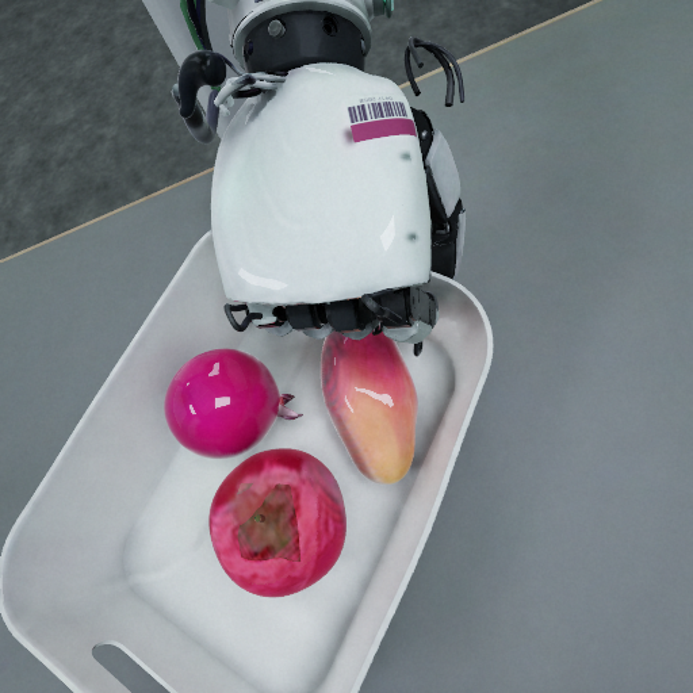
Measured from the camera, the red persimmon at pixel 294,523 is 24.8 cm away.
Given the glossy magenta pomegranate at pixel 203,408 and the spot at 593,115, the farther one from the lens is the spot at 593,115.
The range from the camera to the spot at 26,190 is 166.2 cm.
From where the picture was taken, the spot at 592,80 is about 39.9 cm away.
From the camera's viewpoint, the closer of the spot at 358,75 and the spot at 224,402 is the spot at 358,75.
